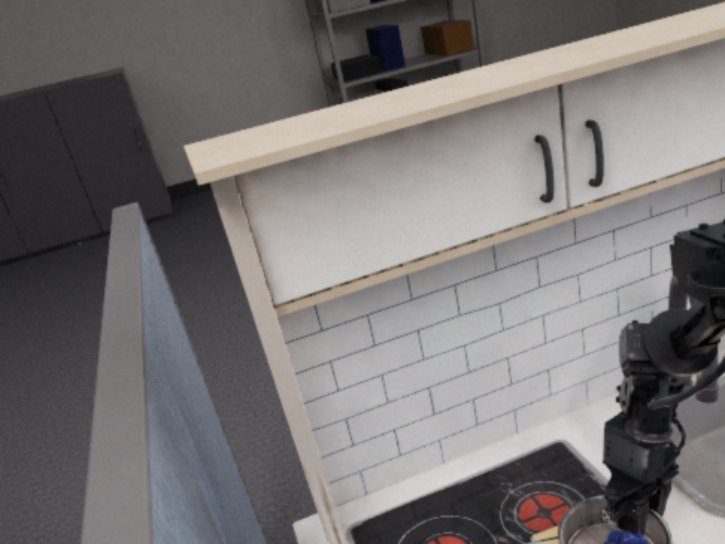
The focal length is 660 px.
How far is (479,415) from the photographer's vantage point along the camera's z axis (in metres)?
0.770

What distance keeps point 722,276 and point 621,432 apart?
1.083 feet

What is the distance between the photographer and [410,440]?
29.59 inches

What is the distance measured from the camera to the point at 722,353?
2.795 feet

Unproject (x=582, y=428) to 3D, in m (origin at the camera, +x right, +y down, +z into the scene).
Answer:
(0.264, 0.188, 0.782)

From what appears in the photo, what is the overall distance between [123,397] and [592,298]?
20.26 inches

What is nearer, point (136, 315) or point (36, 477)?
point (136, 315)

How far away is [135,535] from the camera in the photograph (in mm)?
414

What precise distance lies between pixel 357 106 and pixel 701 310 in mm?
319

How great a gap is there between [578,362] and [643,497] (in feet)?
0.770

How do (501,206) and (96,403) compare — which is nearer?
(96,403)

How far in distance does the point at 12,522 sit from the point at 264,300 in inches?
67.99

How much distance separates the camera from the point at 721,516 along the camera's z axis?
2.045 feet

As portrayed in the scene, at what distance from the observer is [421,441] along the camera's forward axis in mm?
757

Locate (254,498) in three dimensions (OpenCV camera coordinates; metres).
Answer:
(-0.285, 0.598, 1.742)

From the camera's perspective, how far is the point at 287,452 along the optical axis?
74.33 inches

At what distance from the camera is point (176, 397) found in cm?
79.3

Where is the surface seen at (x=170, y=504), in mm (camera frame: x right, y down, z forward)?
(-152, 184, 525)

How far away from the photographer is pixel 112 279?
0.843 m

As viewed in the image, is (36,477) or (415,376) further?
(36,477)

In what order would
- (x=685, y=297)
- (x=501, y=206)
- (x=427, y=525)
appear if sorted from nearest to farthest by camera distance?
(x=501, y=206)
(x=427, y=525)
(x=685, y=297)

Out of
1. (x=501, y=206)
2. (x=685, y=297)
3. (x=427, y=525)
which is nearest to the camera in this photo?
(x=501, y=206)

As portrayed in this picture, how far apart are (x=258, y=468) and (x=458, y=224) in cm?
143.0
